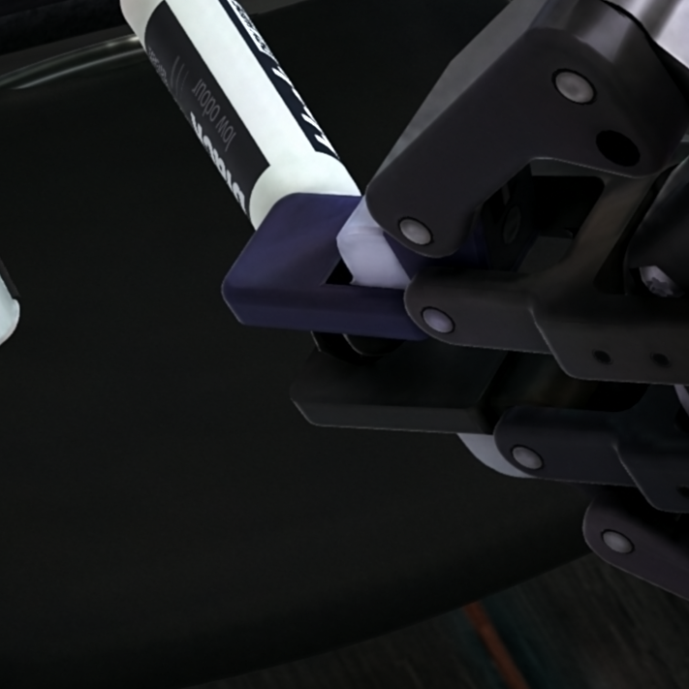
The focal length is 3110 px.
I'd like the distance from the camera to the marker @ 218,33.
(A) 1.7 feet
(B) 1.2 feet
A
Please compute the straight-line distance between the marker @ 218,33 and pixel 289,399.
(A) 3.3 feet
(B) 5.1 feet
A
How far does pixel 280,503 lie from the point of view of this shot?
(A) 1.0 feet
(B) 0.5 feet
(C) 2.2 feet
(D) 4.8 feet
D
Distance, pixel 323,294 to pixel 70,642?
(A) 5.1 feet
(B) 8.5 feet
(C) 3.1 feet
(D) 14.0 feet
C
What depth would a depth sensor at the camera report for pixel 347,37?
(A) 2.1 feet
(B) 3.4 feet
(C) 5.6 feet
C
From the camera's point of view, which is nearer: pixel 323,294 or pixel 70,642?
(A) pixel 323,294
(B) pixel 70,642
A
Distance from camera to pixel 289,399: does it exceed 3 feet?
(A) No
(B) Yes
B
